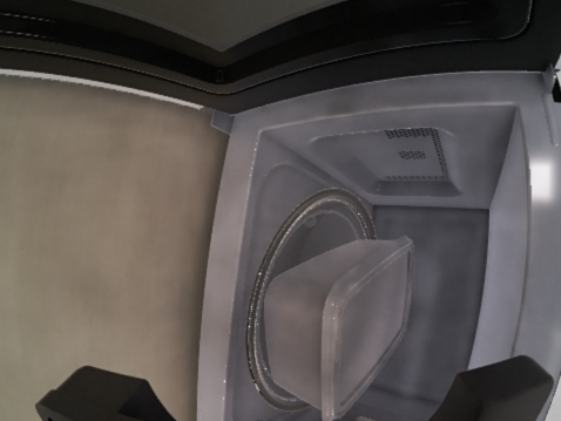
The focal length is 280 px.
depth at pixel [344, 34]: 4.3 in
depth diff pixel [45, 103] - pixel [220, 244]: -3.3 in
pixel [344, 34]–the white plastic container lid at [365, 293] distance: 6.9 in
